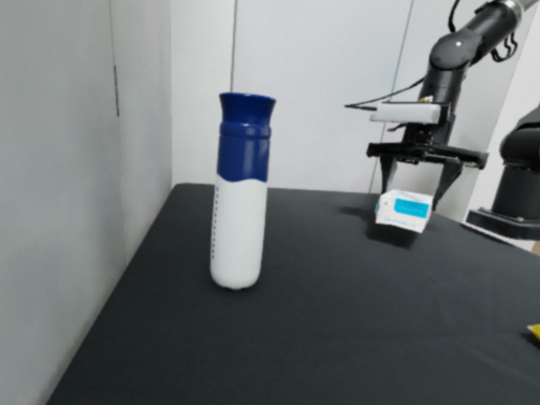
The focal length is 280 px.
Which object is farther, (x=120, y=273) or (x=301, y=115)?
(x=301, y=115)

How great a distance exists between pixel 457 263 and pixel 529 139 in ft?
0.891

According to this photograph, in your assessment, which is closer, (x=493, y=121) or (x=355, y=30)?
(x=355, y=30)

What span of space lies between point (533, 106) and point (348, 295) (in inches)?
41.51

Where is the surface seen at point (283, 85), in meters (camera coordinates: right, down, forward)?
(0.031, -0.277, 0.693)

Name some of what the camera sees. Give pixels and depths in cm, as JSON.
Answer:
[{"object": "white rectangular packet", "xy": [411, 205], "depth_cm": 39.1}]

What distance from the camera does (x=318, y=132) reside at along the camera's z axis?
742mm

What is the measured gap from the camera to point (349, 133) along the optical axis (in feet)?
2.493

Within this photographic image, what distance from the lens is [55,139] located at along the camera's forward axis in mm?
163

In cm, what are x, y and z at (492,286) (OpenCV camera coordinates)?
(26.0, 10.0, 33.3)

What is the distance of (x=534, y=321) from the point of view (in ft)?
0.890

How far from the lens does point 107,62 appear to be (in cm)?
24.7

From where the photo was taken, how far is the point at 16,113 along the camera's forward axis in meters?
0.130

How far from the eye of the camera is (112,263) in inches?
10.31

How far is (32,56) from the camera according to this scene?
0.142 meters

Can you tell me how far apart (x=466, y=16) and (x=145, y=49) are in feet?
2.646

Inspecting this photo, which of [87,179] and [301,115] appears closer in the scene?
[87,179]

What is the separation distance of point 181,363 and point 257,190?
0.142 m
